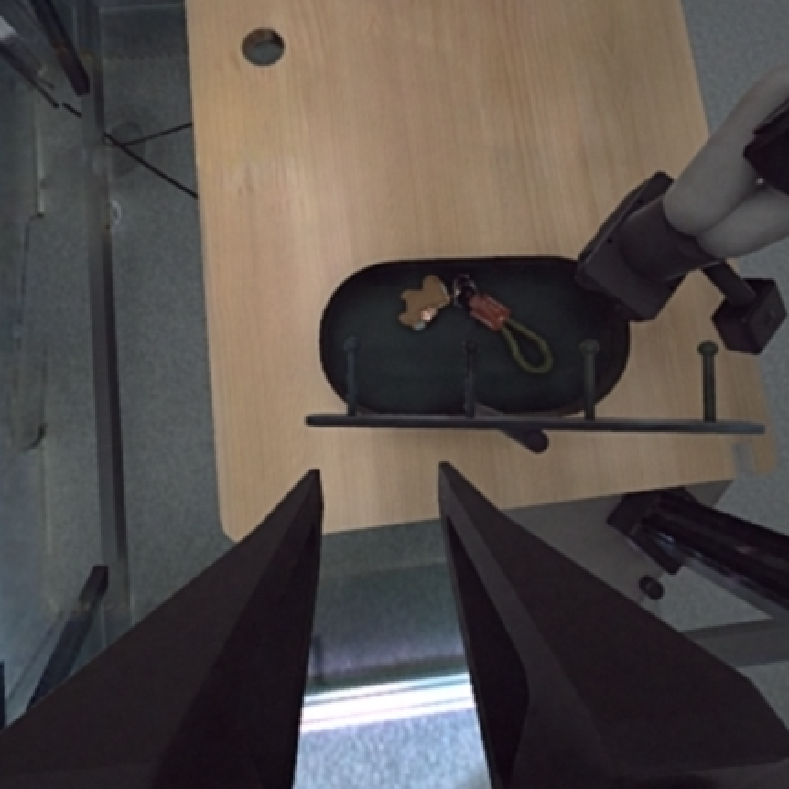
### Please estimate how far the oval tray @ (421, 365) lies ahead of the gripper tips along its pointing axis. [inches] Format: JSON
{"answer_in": 10.1}

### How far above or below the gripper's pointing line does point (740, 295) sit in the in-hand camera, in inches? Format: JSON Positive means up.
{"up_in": 0.4}

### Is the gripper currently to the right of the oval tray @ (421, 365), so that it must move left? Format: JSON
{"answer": false}

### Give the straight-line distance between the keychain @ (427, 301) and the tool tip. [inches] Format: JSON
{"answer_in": 11.3}

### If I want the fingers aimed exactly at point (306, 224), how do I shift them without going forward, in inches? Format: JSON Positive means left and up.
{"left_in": 2.9, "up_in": 1.5}

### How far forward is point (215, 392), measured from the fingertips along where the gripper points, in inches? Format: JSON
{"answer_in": 10.5}

